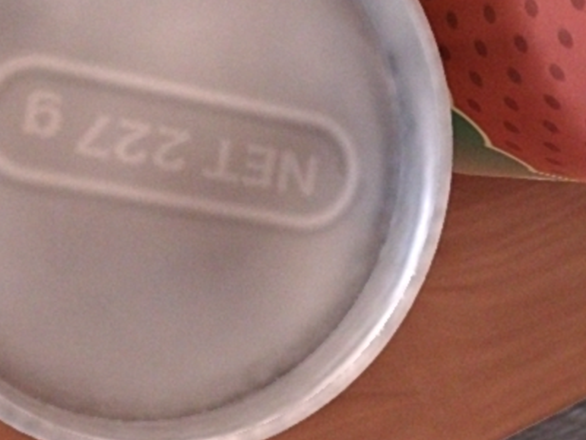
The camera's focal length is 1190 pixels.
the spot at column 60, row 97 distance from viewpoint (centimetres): 12.5
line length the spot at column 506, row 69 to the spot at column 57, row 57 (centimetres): 5.8
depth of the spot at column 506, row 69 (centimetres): 15.1
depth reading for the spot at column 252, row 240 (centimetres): 13.6
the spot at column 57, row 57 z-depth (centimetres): 12.5
